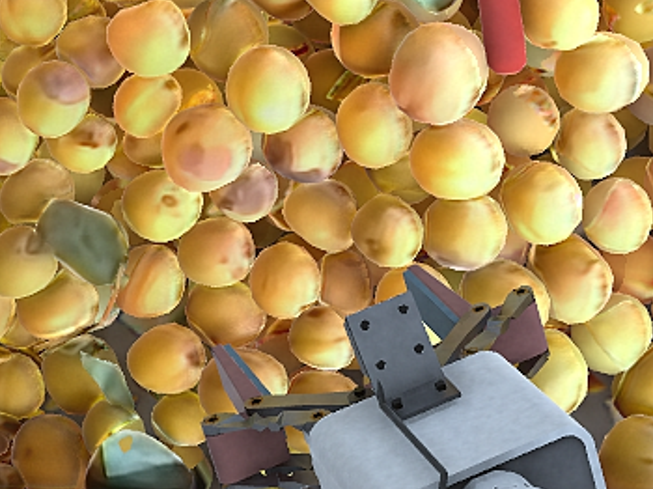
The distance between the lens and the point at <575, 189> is 1.4 m.
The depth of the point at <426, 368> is 1.2 m.
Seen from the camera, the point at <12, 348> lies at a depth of 1.5 m.
